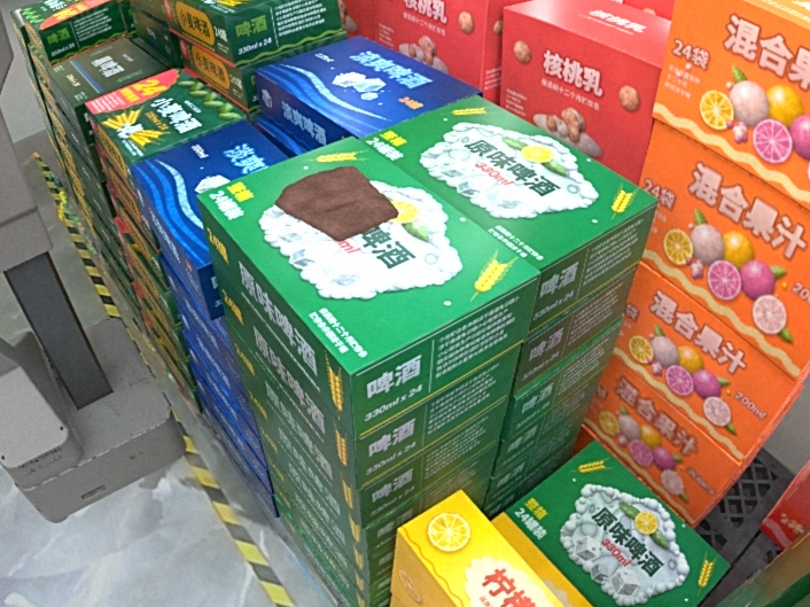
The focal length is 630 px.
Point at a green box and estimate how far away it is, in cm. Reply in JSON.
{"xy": [348, 316], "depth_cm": 68.5}
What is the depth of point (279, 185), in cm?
88.6
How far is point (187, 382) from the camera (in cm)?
174.4
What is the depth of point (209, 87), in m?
1.459
